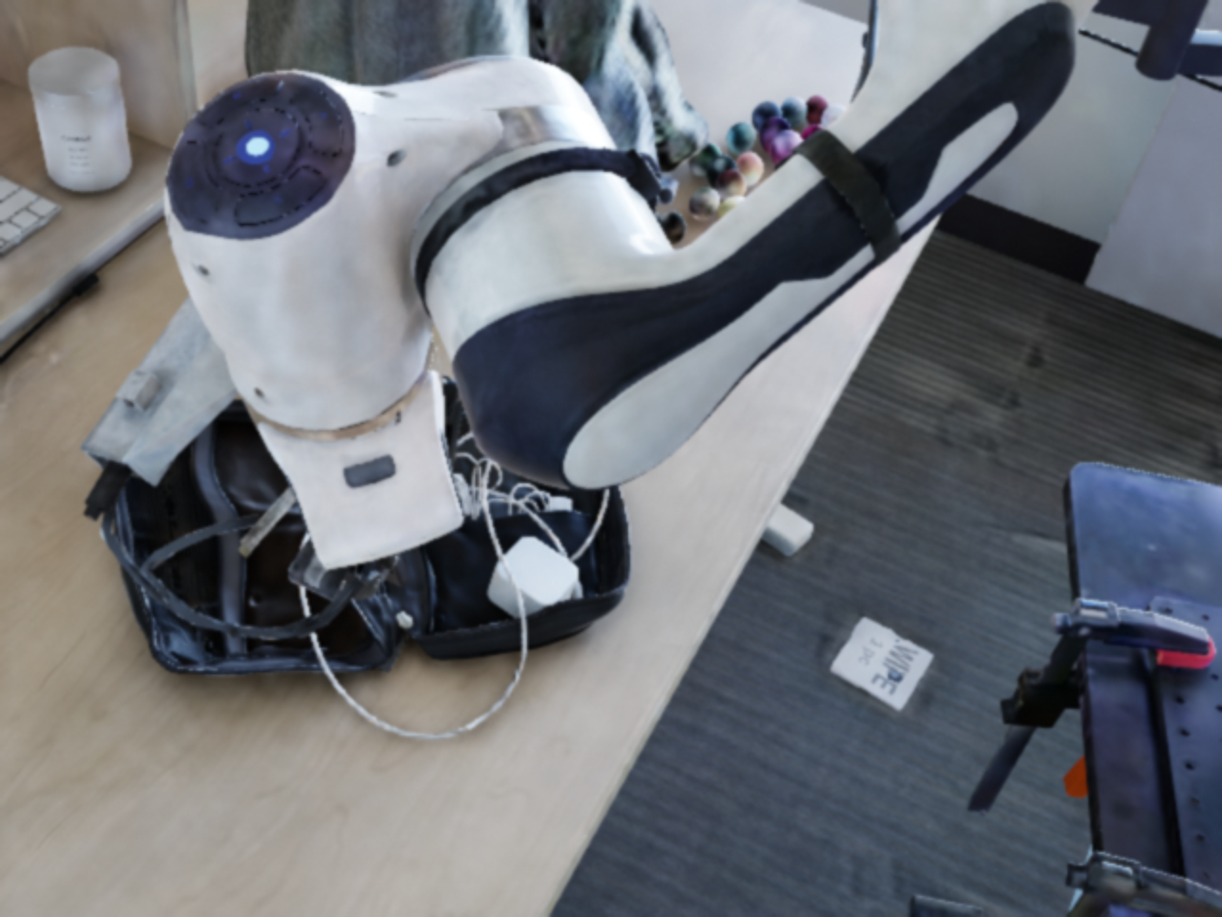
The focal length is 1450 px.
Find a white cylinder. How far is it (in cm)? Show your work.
Pixel: (98, 159)
Endpoints: (68, 47), (97, 190)
Size in the image = √((97 − 68)² + (190 − 47)²) = 146 px
Actual size ≈ 11.1 cm
Depth = focal length × actual size ÷ size in the image = 1450 × 11.1 ÷ 146 = 110.2 cm
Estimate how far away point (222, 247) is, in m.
0.504
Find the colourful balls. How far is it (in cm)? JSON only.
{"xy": [730, 180], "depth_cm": 126.7}
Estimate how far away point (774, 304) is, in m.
0.522
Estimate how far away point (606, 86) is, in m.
1.148
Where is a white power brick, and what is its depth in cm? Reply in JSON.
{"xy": [556, 581], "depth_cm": 92.8}
